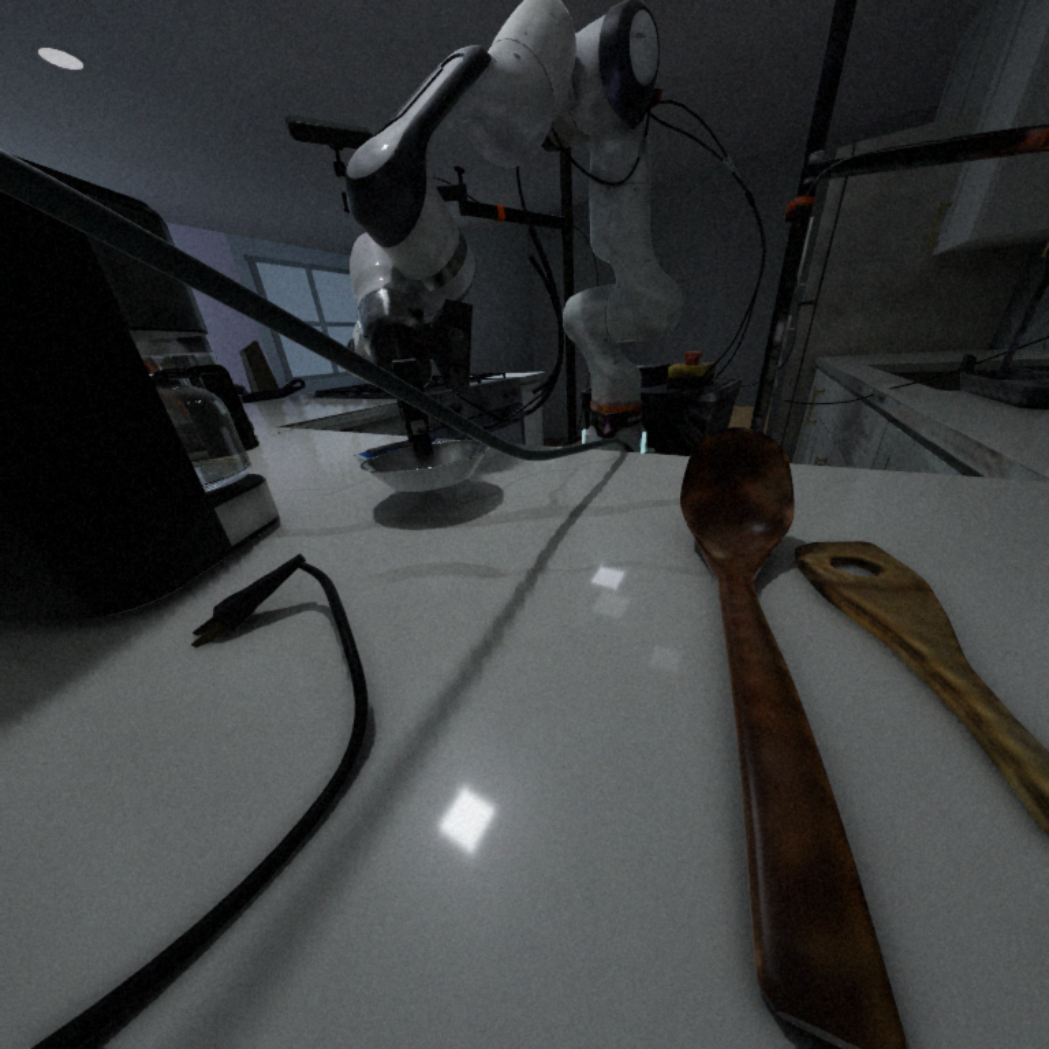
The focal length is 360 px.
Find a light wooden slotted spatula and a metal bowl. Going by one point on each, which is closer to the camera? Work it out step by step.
Light wooden slotted spatula: at (900, 593), depth ≈ 19.8 cm
Metal bowl: at (406, 474), depth ≈ 33.0 cm
Depths: 19.8 < 33.0
Closer: light wooden slotted spatula
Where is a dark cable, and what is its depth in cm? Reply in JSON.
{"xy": [115, 234], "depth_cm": 9.7}
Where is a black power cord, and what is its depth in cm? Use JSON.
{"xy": [104, 1010], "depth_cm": 8.8}
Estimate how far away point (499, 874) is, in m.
0.11
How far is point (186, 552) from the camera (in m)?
0.27
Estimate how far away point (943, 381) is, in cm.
126.7
